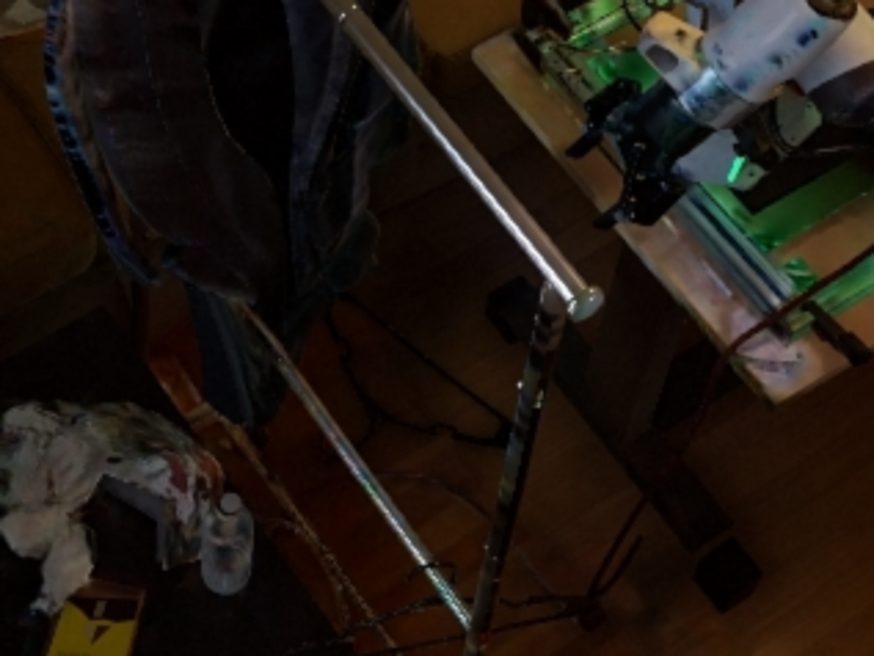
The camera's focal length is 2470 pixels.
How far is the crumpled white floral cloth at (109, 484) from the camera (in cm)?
321.1
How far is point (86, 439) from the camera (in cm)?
313.1
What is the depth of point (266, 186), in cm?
273.8
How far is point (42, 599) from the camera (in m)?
3.061
